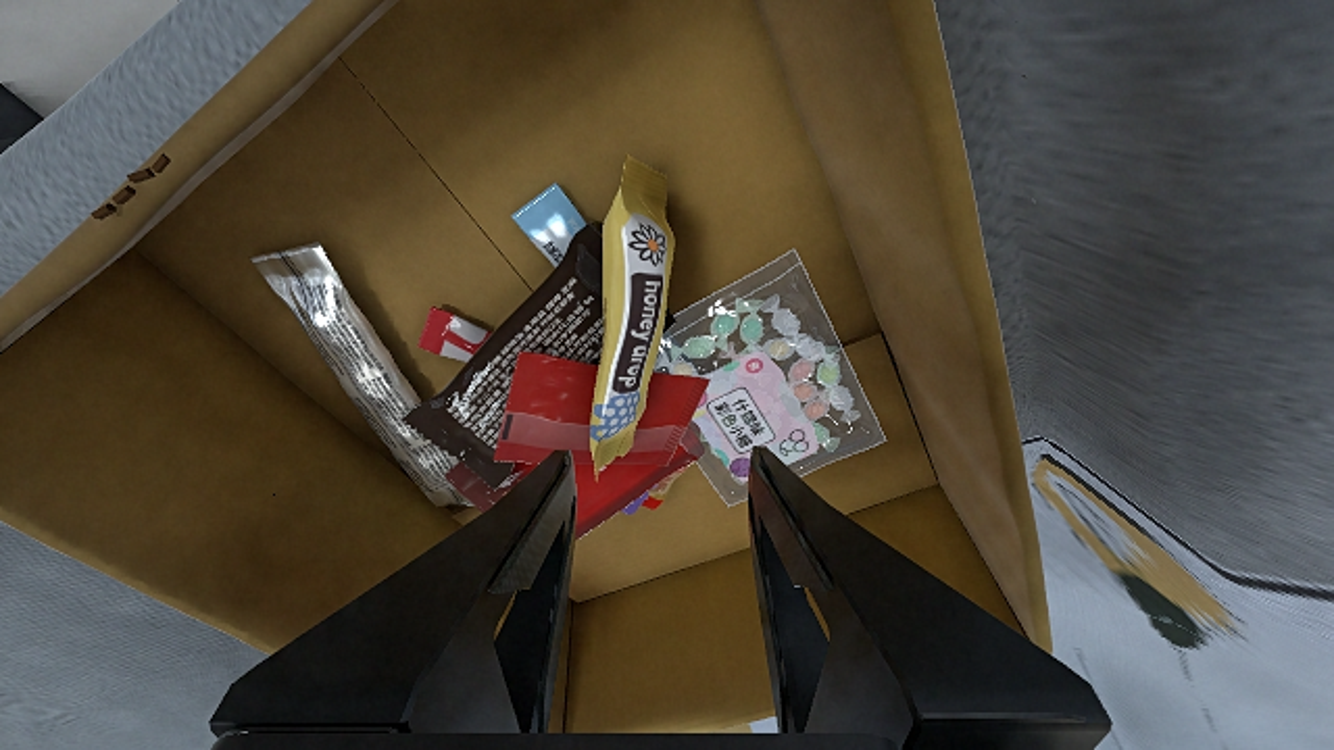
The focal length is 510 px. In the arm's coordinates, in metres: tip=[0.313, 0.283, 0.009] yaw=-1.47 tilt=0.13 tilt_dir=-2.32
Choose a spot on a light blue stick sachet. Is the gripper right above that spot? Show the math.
Light blue stick sachet: pixel (545, 217)
Going straight down, the gripper lands at: (649, 336)
Error right in the image ≈ -0.037 m
Error up in the image ≈ 0.028 m
Image right, in the arm's axes = (cos(yaw), sin(yaw)) = (cos(-1.47), sin(-1.47)) = (0.101, -0.995)
Image up, in the arm's axes = (-sin(yaw), cos(yaw)) = (0.995, 0.101)
Move = error right * image right + error up * image up = -0.037 * (0.101, -0.995) + 0.028 * (0.995, 0.101) = (0.024, 0.040) m
New position = tip + move = (0.313, 0.283) + (0.024, 0.040) = (0.337, 0.323) m
Distance to move = sqrt(0.024^2 + 0.040^2) = 0.047 m
Lined up (within 0.02 m)? 0.047 >= 0.02, so no
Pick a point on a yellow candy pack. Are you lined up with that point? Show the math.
Yellow candy pack: pixel (649, 232)
Going straight down, the gripper lands at: (649, 336)
Error right in the image ≈ 0.001 m
Error up in the image ≈ 0.033 m
Image right, in the arm's axes = (cos(yaw), sin(yaw)) = (cos(-1.47), sin(-1.47)) = (0.101, -0.995)
Image up, in the arm's axes = (-sin(yaw), cos(yaw)) = (0.995, 0.101)
Move = error right * image right + error up * image up = 0.001 * (0.101, -0.995) + 0.033 * (0.995, 0.101) = (0.033, 0.002) m
New position = tip + move = (0.313, 0.283) + (0.033, 0.002) = (0.346, 0.285) m
Distance to move = sqrt(0.033^2 + 0.002^2) = 0.033 m
Lined up (within 0.02 m)? 0.033 >= 0.02, so no
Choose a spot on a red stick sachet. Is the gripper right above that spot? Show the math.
Red stick sachet: pixel (459, 338)
Going straight down, the gripper lands at: (649, 336)
Error right in the image ≈ -0.082 m
Error up in the image ≈ -0.024 m
Image right, in the arm's axes = (cos(yaw), sin(yaw)) = (cos(-1.47), sin(-1.47)) = (0.101, -0.995)
Image up, in the arm's axes = (-sin(yaw), cos(yaw)) = (0.995, 0.101)
Move = error right * image right + error up * image up = -0.082 * (0.101, -0.995) + (-0.024) * (0.995, 0.101) = (-0.032, 0.079) m
New position = tip + move = (0.313, 0.283) + (-0.032, 0.079) = (0.281, 0.362) m
Distance to move = sqrt((-0.032)^2 + 0.079^2) = 0.085 m
Lined up (within 0.02 m)? 0.085 >= 0.02, so no
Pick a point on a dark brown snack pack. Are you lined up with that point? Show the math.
Dark brown snack pack: pixel (476, 411)
Going straight down, the gripper lands at: (649, 336)
Error right in the image ≈ -0.070 m
Error up in the image ≈ -0.036 m
Image right, in the arm's axes = (cos(yaw), sin(yaw)) = (cos(-1.47), sin(-1.47)) = (0.101, -0.995)
Image up, in the arm's axes = (-sin(yaw), cos(yaw)) = (0.995, 0.101)
Move = error right * image right + error up * image up = -0.070 * (0.101, -0.995) + (-0.036) * (0.995, 0.101) = (-0.043, 0.066) m
New position = tip + move = (0.313, 0.283) + (-0.043, 0.066) = (0.270, 0.349) m
Distance to move = sqrt((-0.043)^2 + 0.066^2) = 0.079 m
Lined up (within 0.02 m)? 0.079 >= 0.02, so no
